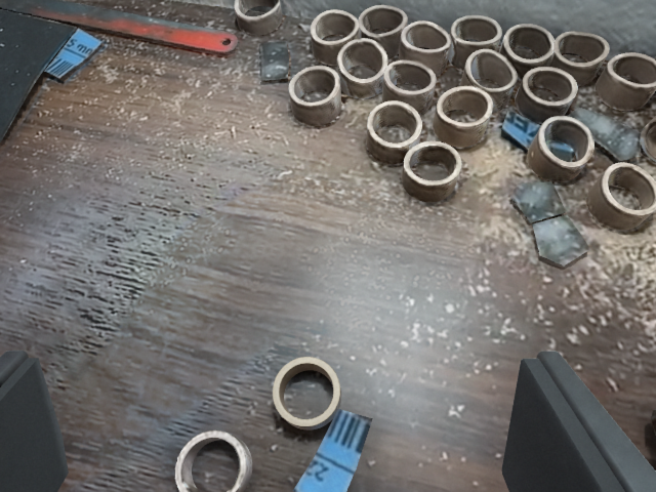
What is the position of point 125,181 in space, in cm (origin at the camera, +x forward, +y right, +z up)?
(20.1, -8.0, 2.5)

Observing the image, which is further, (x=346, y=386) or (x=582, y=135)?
(x=582, y=135)

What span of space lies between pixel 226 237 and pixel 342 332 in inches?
2.22

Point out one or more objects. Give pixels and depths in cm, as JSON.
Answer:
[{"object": "brown ring", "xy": [183, 462], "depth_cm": 14.8}, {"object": "hacksaw blade", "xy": [129, 23], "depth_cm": 23.3}]

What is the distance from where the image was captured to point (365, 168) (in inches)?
7.77

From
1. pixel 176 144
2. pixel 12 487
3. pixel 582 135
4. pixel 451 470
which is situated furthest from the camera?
pixel 176 144

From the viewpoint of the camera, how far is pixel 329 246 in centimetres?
18.4

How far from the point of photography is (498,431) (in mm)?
156

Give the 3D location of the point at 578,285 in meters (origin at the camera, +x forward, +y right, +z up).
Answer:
(0.174, 0.086, -0.013)

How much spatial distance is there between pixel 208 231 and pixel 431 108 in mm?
102

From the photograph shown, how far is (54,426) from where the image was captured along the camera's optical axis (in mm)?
98

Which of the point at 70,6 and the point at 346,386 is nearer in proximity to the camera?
the point at 346,386

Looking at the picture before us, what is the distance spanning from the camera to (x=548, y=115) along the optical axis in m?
0.196

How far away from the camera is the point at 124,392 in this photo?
0.547 ft

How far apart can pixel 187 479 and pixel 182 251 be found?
0.077 meters

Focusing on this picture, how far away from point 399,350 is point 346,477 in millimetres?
42

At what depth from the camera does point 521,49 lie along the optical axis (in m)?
0.218

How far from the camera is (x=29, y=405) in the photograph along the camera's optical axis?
0.295ft
